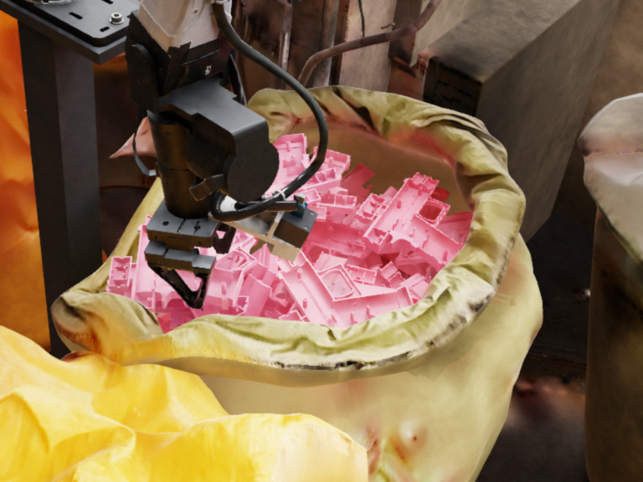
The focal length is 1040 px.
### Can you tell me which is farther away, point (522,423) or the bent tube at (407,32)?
Point (522,423).

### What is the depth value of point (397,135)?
1.25 m.

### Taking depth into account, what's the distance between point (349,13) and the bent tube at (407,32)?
0.15 m.

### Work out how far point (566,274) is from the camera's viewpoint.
2.08 m.

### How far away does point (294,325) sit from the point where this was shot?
0.96 m.

